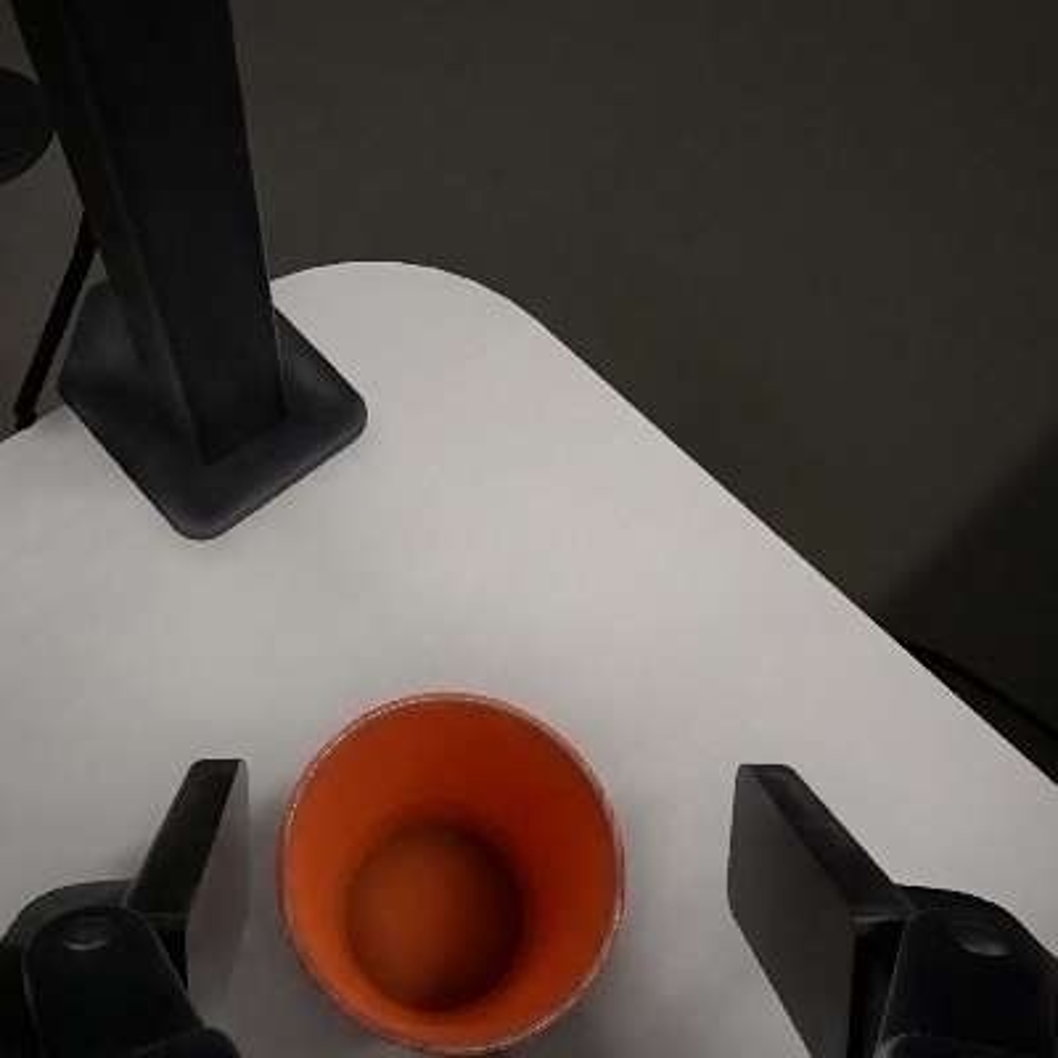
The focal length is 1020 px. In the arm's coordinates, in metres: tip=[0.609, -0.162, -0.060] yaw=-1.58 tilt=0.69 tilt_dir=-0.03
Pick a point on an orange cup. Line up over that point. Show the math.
Orange cup: at (514, 876)
Going straight down, the gripper lands at: (469, 840)
Offset right in the image ≈ 0.007 m
Offset up in the image ≈ -0.005 m
Image right, in the arm's axes = (cos(yaw), sin(yaw)) = (cos(-1.58), sin(-1.58)) = (-0.009, -1.000)
Image up, in the arm's axes = (-sin(yaw), cos(yaw)) = (1.000, -0.009)
Move = offset right * image right + offset up * image up = 0.007 * (-0.009, -1.000) + (-0.005) * (1.000, -0.009) = (-0.005, -0.007) m
Target = tip + move = (0.609, -0.162) + (-0.005, -0.007) = (0.604, -0.169) m
Distance to move = sqrt((-0.005)^2 + (-0.007)^2) = 0.009 m
Lined up to begin with (within 0.02 m)? 0.009 < 0.02, so yes
